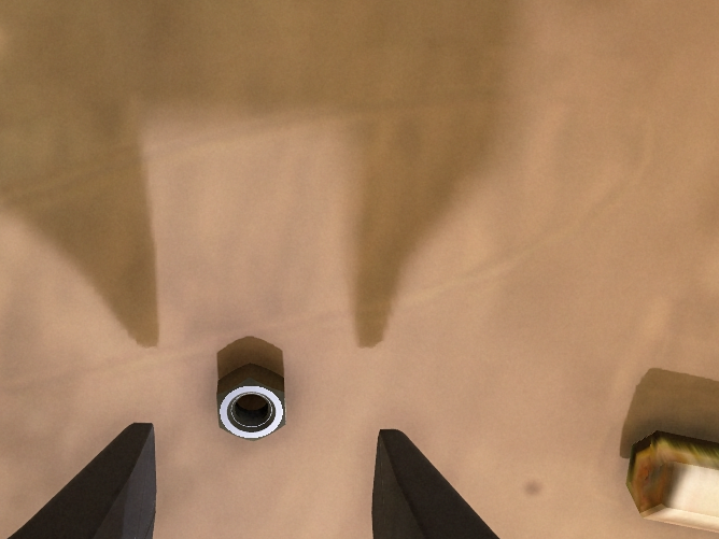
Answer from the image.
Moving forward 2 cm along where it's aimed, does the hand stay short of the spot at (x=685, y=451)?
no

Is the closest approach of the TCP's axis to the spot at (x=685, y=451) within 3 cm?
no

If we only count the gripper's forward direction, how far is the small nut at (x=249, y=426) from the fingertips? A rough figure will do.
~1 cm

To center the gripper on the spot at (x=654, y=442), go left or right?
right

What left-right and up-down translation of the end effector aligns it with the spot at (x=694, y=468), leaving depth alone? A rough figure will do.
right by 6 cm, down by 1 cm

